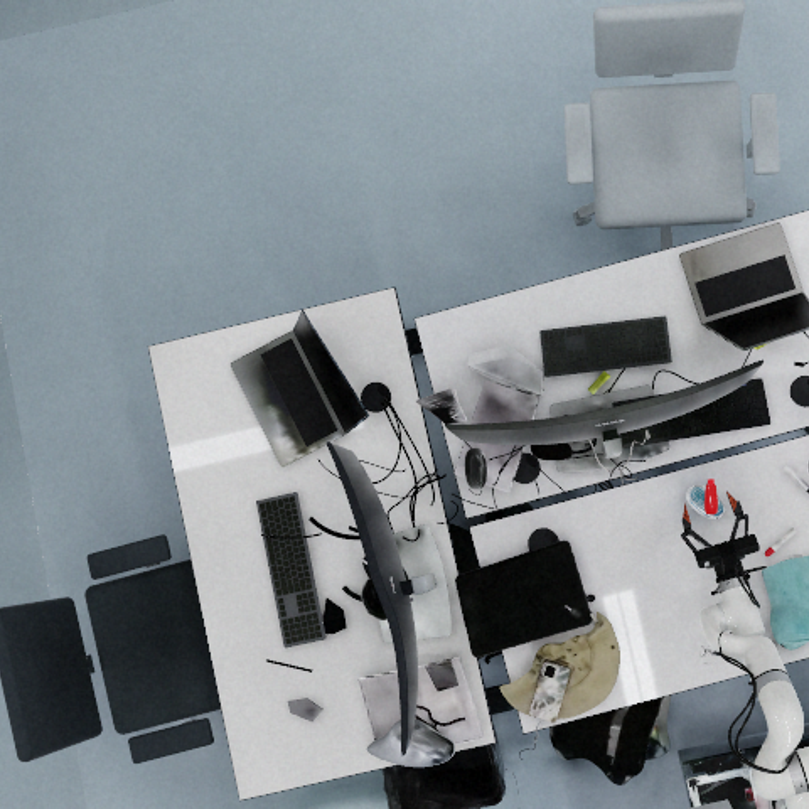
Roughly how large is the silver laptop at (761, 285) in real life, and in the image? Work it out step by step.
Actual span ≈ 30.4 cm
Edges: (696, 307), (797, 274)
Span in pixels = √((797 − 696)² + (307 − 274)²) = 106 px
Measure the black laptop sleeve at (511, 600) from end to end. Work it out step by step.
Actual span ≈ 34.6 cm
Edges: (463, 615), (581, 581)
Span in pixels = √((581 − 463)² + (615 − 581)²) = 123 px
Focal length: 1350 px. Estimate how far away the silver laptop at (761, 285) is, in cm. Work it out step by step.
Distance = focal length × actual span ÷ span in pixels = 1350 × 30.4 ÷ 106 = 387.2 cm
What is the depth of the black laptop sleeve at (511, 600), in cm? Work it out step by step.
Distance = focal length × actual span ÷ span in pixels = 1350 × 34.6 ÷ 123 = 379.8 cm
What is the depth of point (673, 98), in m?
4.274
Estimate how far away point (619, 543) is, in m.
3.843
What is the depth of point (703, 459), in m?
4.620
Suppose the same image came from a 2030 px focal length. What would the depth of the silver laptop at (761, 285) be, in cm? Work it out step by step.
Distance = focal length × actual span ÷ span in pixels = 2030 × 30.4 ÷ 106 = 582.2 cm
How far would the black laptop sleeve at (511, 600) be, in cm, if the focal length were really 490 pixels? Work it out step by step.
Distance = focal length × actual span ÷ span in pixels = 490 × 34.6 ÷ 123 = 137.8 cm
